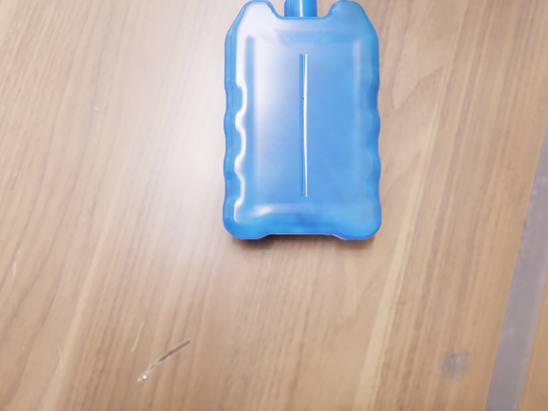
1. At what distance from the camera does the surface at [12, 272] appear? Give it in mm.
182
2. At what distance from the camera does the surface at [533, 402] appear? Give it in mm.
186
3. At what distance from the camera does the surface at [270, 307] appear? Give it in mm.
185
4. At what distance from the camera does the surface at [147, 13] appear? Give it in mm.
194
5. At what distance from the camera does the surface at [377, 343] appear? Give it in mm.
186
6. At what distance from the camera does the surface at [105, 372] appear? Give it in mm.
180
